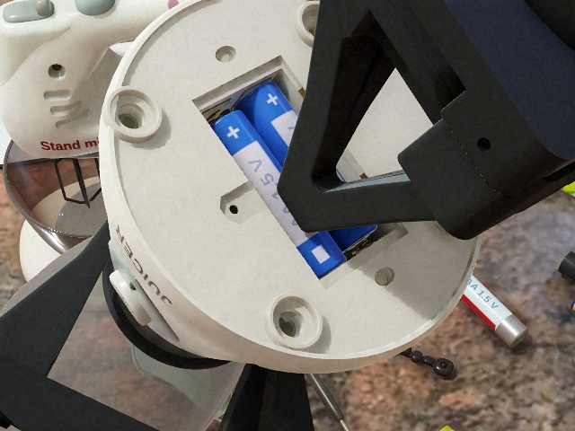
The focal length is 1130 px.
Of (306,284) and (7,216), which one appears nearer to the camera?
(306,284)

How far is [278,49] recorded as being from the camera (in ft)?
1.00

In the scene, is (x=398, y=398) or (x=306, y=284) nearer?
(x=306, y=284)

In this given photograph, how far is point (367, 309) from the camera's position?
0.29m

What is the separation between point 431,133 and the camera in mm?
198

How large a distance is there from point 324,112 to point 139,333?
12.4 cm

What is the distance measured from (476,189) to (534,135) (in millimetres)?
16

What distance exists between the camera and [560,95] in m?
0.19

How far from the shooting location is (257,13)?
308 mm

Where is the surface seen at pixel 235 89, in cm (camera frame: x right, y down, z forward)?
(-1.4, -3.3, 29.7)

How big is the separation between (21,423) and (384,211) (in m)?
0.11

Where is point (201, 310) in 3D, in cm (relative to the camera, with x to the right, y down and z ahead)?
(-2.0, 2.2, 26.5)

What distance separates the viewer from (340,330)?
28.0 centimetres

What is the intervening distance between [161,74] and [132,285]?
0.06 meters

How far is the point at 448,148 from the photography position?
0.20 meters

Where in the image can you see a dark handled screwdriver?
[324,399]

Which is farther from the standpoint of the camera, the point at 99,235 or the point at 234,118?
the point at 99,235

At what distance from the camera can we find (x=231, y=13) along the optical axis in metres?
0.30
